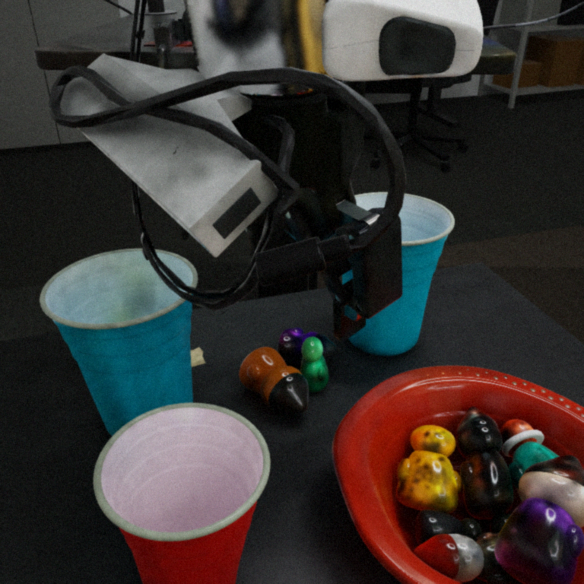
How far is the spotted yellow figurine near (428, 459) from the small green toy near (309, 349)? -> About 5.1 in, straight-line.
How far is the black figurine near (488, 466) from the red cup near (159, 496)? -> About 7.4 in, straight-line.
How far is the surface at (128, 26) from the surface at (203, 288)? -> About 48.7 in, straight-line.
